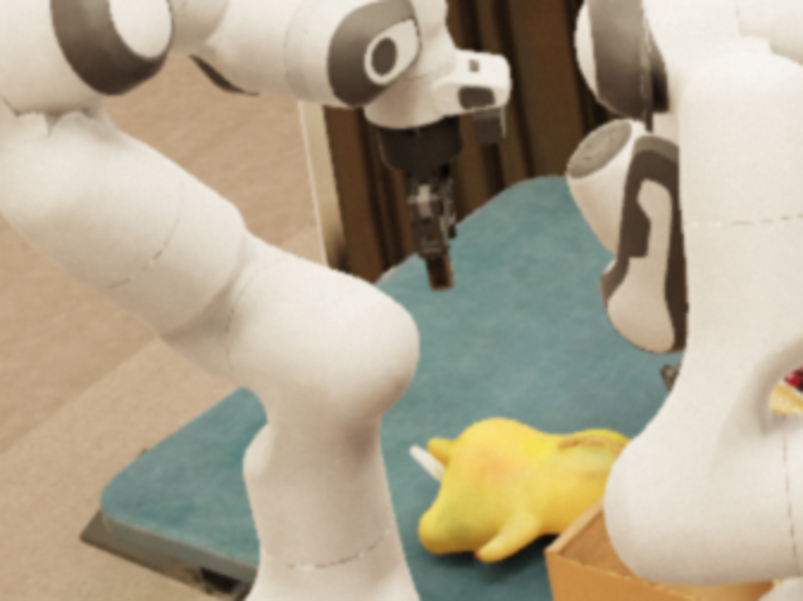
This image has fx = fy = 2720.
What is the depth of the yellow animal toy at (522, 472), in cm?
247.1
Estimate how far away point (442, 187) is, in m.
2.44
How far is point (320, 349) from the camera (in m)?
2.05
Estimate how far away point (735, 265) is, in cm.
179.9
